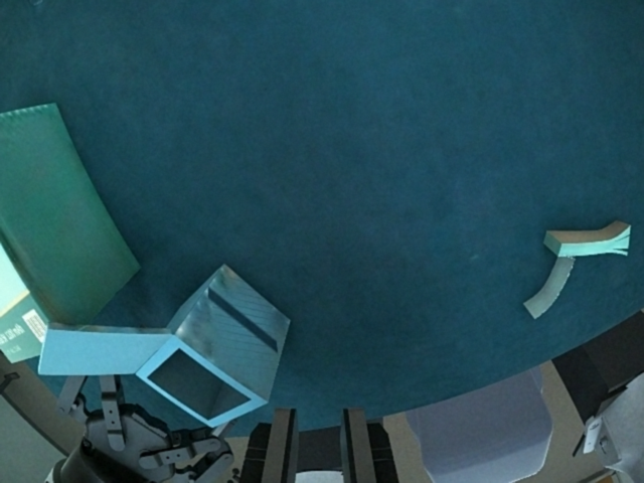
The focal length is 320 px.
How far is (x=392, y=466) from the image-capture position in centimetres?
7.3

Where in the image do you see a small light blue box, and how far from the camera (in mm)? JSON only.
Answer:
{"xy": [221, 338], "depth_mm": 182}

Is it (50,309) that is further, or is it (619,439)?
(619,439)

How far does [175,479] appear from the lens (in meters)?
0.195

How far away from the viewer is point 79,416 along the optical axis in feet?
0.559

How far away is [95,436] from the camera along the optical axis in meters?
0.168

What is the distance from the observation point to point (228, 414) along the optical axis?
0.615 ft

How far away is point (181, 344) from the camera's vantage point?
160mm

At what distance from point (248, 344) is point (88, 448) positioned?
16.7 centimetres

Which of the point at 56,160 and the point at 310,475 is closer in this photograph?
the point at 56,160

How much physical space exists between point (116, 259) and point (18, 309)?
0.089m

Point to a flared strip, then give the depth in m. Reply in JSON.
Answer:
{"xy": [562, 239], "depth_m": 0.177}

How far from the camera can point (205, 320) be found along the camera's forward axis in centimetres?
18.1

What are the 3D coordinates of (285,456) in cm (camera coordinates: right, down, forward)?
(-1.0, 5.9, 7.4)

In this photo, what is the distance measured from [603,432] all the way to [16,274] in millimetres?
681

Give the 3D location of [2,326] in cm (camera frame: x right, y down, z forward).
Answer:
(-26.3, 7.0, 16.1)

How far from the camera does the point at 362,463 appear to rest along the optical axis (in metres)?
0.072

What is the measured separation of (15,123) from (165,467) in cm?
28.2

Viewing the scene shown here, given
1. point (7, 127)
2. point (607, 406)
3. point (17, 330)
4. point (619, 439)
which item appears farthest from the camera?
point (607, 406)
